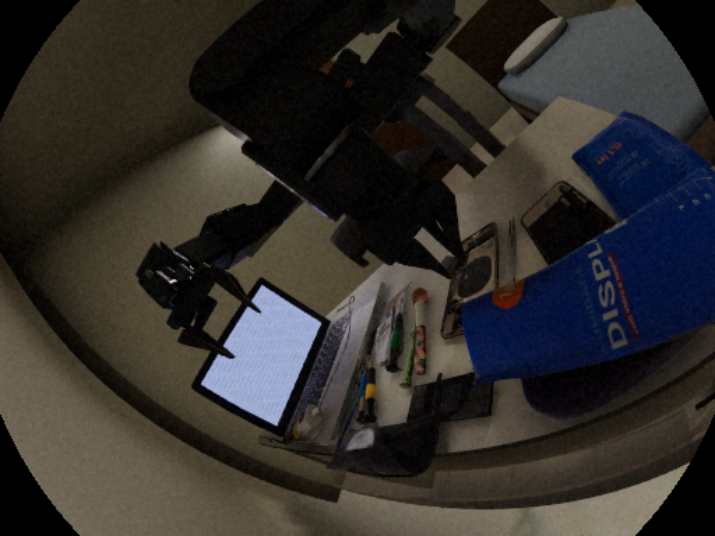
camera range to the floral handle brush at (418, 303) ... 13.5 inches
camera range to the black glasses case at (398, 450) ... 7.3 inches
camera range to pixel (229, 317) ... 59.6 inches
camera range to the blue screen package at (531, 331) ... 4.1 inches
camera range to pixel (84, 302) ... 37.9 inches
camera range to pixel (138, 404) ... 36.4 inches
real distance the floral handle brush at (418, 303) to the blue screen package at (531, 331) ... 9.4 inches
